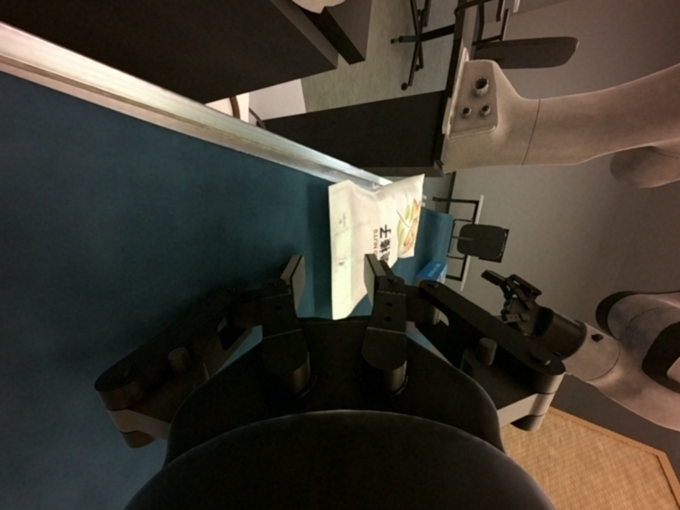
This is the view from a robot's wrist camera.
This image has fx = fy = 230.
1. I need the actual distance from the spot at pixel 179,343 to the spot at pixel 242,358, not the on-screen one. Give it in m. Number only.
0.024
2. What's the range from the camera to the spot at pixel 508,384 in m? Number only.
0.069
3. Could you estimate how far the spot at pixel 412,341 is from the camera in m? Number only.
0.077
